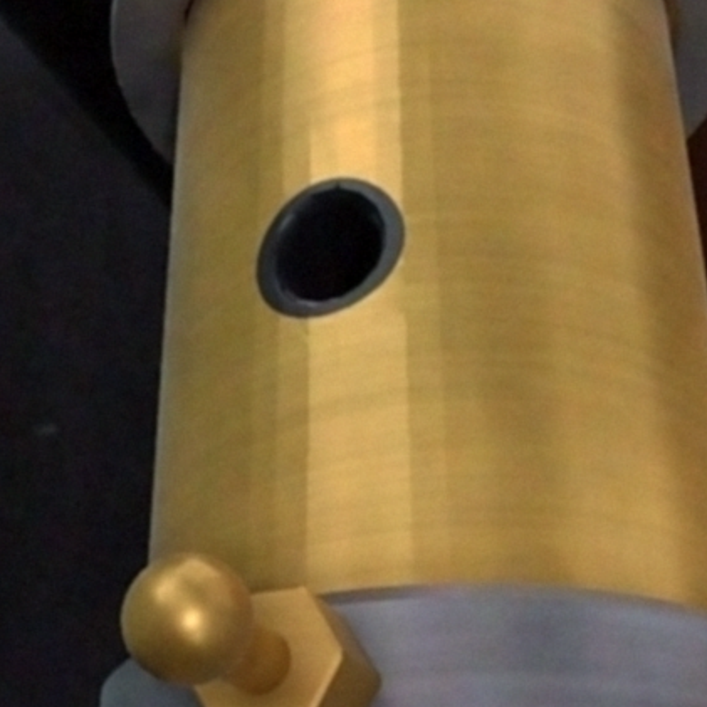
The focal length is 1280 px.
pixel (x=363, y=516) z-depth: 0.086 metres
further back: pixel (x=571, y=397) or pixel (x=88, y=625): Pixel (x=88, y=625)
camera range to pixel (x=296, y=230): 0.101 metres
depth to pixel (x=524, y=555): 0.084 metres
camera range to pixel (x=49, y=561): 0.260 metres
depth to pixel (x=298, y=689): 0.071 metres
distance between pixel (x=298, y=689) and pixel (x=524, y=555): 0.020 metres
